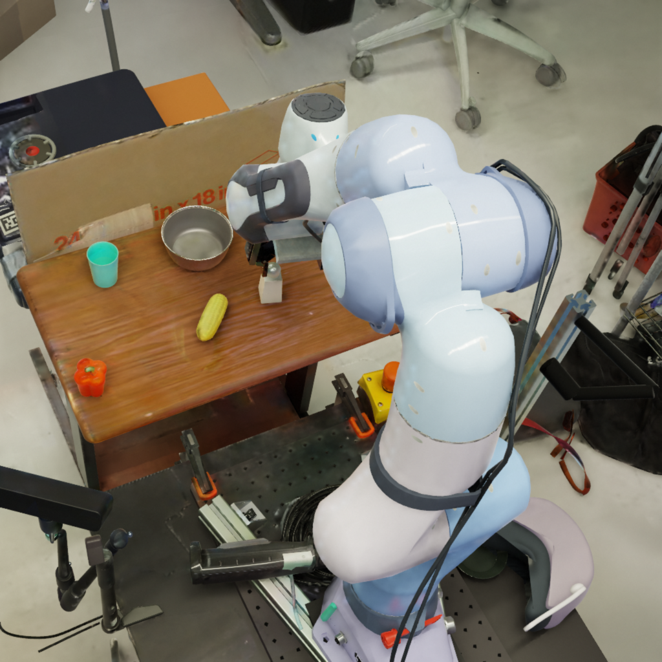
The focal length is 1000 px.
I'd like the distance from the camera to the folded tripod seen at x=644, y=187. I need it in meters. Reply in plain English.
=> The camera is separated from the folded tripod seen at x=644, y=187 by 2.40 m.
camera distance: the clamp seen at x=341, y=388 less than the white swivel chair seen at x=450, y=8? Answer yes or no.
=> yes
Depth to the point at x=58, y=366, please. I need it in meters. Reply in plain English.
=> From where the picture was taken, the point at x=58, y=366 is about 1.54 m away.
